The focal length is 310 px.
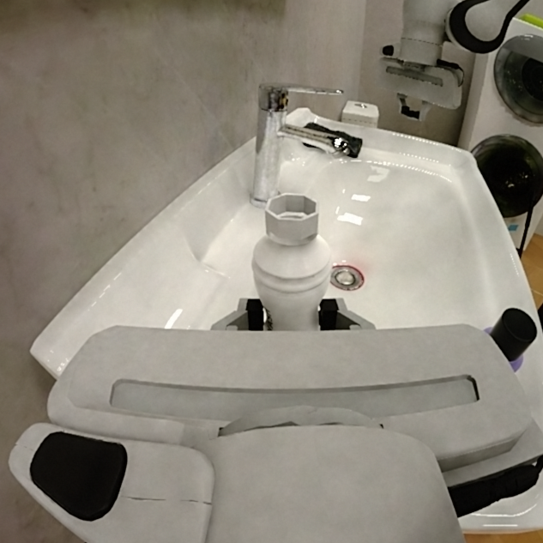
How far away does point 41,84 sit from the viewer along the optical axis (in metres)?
0.16

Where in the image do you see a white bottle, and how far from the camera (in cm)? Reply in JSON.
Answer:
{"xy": [276, 262], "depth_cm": 13.9}

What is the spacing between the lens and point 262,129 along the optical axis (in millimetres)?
404

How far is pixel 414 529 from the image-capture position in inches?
1.53

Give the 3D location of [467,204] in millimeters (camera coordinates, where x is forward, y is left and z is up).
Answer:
(506, -381, 129)

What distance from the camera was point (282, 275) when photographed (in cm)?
13.8

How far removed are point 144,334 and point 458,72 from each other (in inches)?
24.57

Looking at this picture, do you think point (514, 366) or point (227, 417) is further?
point (514, 366)

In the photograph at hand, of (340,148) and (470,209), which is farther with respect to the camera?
(470,209)

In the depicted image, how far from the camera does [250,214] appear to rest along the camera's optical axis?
472mm

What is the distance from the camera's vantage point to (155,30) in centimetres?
24.8

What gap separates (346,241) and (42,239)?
1.751ft

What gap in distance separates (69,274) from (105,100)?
17.0cm

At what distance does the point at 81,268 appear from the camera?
0.881 ft

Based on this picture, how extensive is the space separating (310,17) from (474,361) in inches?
36.27

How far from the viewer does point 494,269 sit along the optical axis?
359 mm

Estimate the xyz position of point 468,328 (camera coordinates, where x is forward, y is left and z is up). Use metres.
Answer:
(0.132, -0.099, -0.029)

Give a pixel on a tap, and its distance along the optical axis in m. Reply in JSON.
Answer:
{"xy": [268, 99], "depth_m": 0.370}

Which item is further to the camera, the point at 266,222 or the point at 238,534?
the point at 266,222
